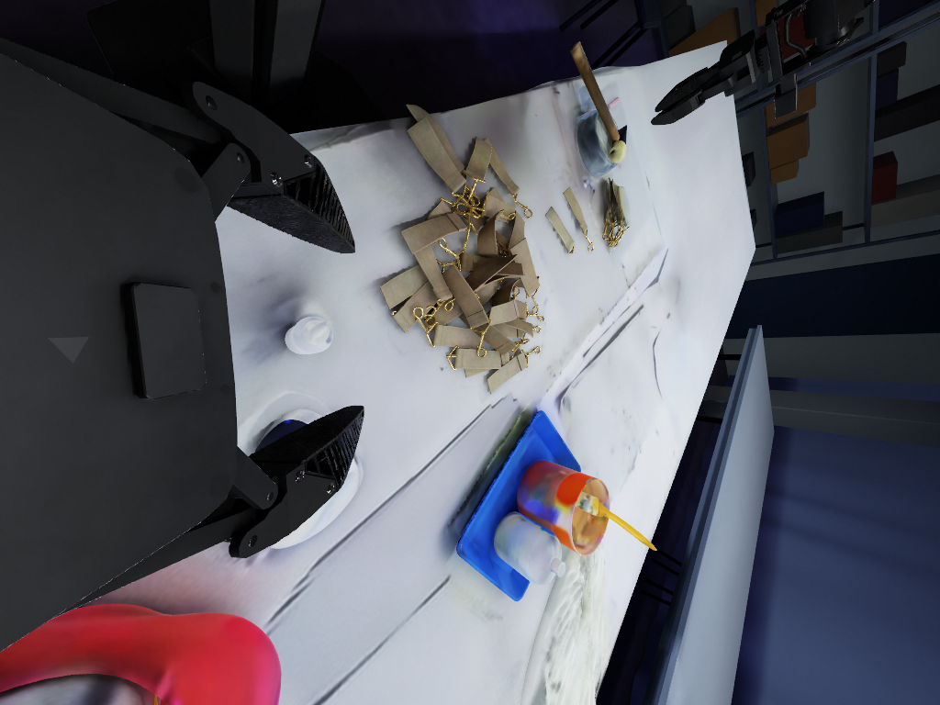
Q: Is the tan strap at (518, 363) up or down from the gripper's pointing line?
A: down
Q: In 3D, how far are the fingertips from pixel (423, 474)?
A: ~32.7 centimetres
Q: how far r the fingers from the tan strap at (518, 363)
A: ~41.1 centimetres
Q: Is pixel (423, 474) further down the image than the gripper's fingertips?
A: yes
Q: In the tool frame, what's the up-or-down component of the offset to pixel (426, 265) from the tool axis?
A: 9.2 centimetres up
